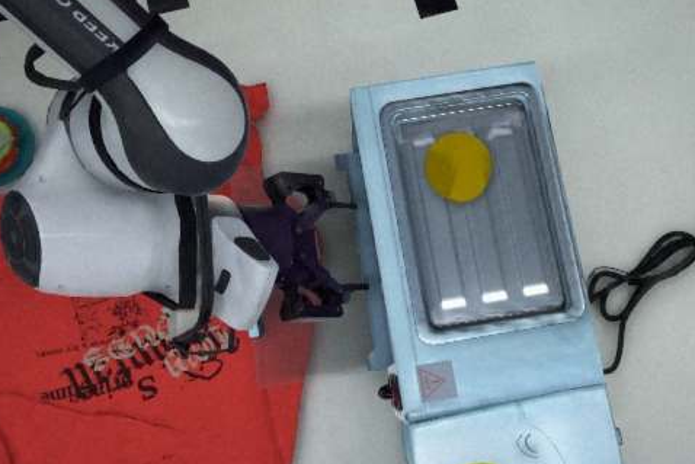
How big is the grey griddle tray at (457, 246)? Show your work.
Physical size ≈ 22.8 cm
Edge pixels: (460, 91), (503, 332)
Size in the image = sqrt((503 - 460)^2 + (332 - 91)^2) = 245 px
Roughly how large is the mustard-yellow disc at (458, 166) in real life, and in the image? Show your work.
Physical size ≈ 6.3 cm
Edge pixels: (427, 151), (488, 181)
Size in the image = sqrt((488 - 427)^2 + (181 - 151)^2) = 68 px
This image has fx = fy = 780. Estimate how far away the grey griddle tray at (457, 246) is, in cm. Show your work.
Distance = focal length * physical size / size in the image = 780 * 22.8 / 245 = 72.6 cm
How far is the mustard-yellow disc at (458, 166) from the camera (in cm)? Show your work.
Distance = focal length * physical size / size in the image = 780 * 6.3 / 68 = 72.3 cm
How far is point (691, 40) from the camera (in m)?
0.97
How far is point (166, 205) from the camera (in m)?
0.61
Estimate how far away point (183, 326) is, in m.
0.71
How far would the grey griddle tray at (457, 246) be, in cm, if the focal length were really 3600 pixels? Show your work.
Distance = focal length * physical size / size in the image = 3600 * 22.8 / 245 = 335.0 cm
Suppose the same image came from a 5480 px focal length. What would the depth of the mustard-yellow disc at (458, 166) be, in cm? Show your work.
Distance = focal length * physical size / size in the image = 5480 * 6.3 / 68 = 507.7 cm
